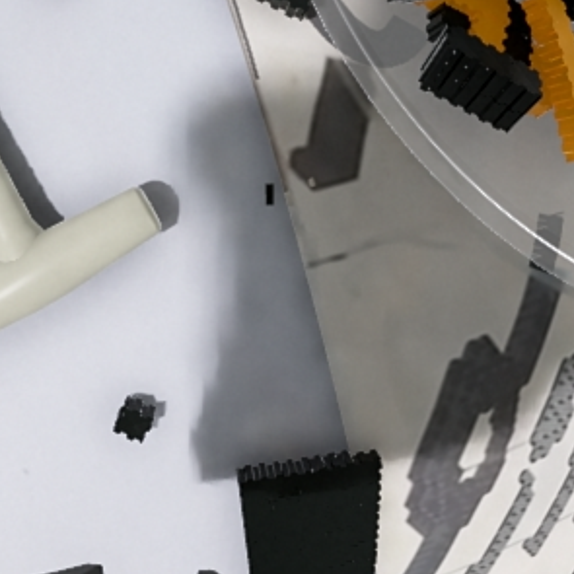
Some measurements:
Question: From the viewpoint of this shot, is the cream hammer @ (32, 257) under 20 cm away?
Answer: Yes.

Question: Is the black block plate @ (337, 501) less than 20 cm from the camera?
Answer: Yes.

Question: How far is the spot at (63, 349) from where the picture was taken, in cm?
Answer: About 9.4 cm.

Question: Need depth of the spot at (419, 242) from the camera. Answer in cm.
Answer: About 10.0 cm.

Question: What's the range from the camera to the spot at (331, 292), in cm?
Answer: About 9.9 cm.

